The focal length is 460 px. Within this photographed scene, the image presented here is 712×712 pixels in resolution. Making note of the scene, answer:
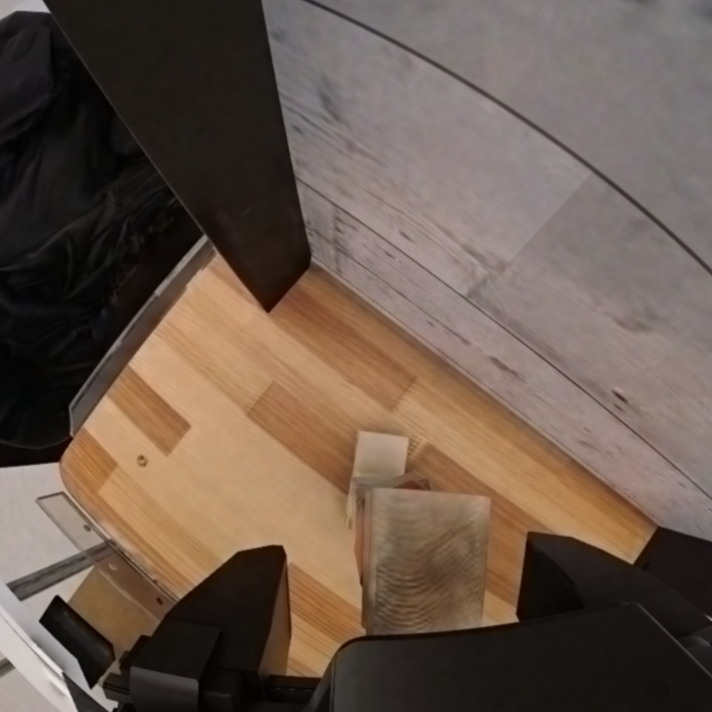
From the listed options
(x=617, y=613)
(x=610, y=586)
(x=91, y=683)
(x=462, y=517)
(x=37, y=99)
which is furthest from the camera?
(x=37, y=99)

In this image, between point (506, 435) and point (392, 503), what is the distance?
0.205m

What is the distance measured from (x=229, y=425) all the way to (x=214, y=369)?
39mm

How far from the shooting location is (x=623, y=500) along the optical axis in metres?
0.286

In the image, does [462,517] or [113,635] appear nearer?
[462,517]

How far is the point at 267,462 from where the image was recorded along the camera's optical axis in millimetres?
291

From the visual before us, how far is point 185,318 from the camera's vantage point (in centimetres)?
30.2

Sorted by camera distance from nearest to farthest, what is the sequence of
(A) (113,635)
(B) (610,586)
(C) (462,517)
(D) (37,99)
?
(B) (610,586) < (C) (462,517) < (D) (37,99) < (A) (113,635)

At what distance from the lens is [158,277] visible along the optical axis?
0.506m

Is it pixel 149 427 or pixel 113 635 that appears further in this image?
pixel 113 635

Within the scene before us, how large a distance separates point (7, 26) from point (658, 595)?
716 mm

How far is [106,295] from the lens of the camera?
434mm

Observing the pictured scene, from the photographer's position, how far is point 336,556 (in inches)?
11.15

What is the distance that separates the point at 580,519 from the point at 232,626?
0.960 ft

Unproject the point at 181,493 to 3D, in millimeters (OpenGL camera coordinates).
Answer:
(-116, -95, -288)

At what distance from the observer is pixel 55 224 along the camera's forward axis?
0.923 feet

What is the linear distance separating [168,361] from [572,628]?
1.003ft

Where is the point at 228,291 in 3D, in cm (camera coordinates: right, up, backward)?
(-8.7, 4.3, -30.5)

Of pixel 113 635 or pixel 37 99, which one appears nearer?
pixel 37 99

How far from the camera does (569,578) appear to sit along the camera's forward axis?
0.074 meters

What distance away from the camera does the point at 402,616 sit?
104mm

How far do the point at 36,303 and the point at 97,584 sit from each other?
0.533 m

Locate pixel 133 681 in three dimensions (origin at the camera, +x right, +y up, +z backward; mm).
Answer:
(-30, -46, -47)
